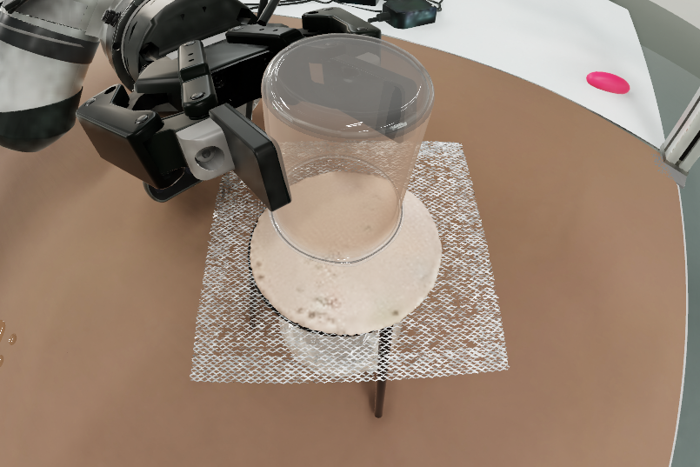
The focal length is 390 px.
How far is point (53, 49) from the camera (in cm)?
18.6
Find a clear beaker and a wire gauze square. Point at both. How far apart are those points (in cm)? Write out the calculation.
Clear beaker: at (334, 150), depth ≈ 8.3 cm
Wire gauze square: at (369, 303), depth ≈ 14.9 cm
Difference in the image plane ≈ 4.3 cm
Depth difference = 14.9 − 8.3 = 6.6 cm
Total distance = √(difference in the image plane² + depth difference²) = √(4.3² + 6.6²) = 7.9 cm
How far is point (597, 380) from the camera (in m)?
0.25
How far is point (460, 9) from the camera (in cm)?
58.9
